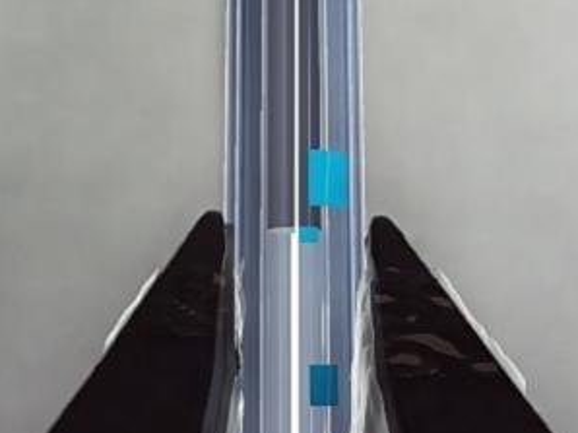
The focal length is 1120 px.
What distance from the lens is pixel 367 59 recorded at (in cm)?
12.7

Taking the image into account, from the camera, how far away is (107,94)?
4.93 inches

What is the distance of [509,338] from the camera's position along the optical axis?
0.123m

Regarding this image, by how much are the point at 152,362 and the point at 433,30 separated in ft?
0.242

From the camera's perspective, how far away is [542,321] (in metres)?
0.123

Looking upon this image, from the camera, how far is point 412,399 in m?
0.062

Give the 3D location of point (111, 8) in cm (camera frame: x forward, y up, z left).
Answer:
(12.7, 2.4, 2.0)

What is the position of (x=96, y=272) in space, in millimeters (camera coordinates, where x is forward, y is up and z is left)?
(122, -6, 21)

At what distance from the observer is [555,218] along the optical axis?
0.125 meters

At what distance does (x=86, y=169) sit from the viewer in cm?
12.4

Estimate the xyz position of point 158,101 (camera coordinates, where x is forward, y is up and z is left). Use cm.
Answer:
(12.5, 1.3, 1.5)

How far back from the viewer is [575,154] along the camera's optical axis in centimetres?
12.6

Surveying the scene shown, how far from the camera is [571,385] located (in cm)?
12.2
